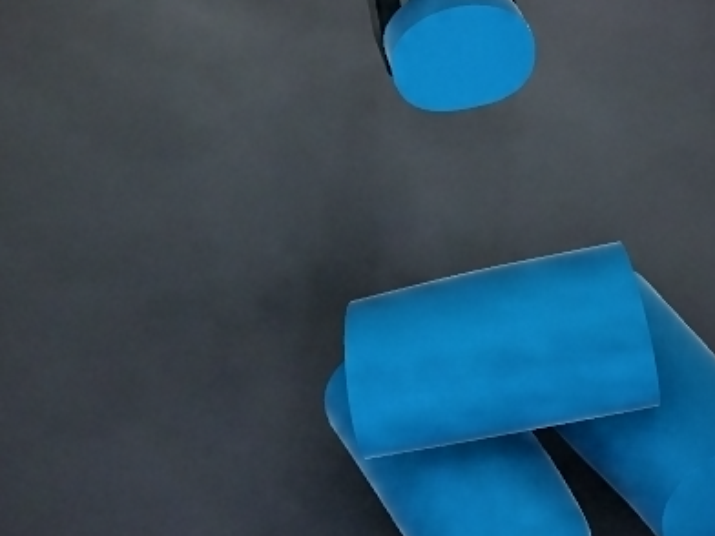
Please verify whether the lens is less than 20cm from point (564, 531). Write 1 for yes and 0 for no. 0
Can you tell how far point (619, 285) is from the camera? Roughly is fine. roughly 33cm
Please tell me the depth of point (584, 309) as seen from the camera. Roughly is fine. roughly 33cm
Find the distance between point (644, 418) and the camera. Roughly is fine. roughly 34cm
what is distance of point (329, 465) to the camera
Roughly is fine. roughly 38cm
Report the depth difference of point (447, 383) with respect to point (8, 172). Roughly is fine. roughly -15cm
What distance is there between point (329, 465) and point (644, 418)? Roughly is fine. roughly 7cm
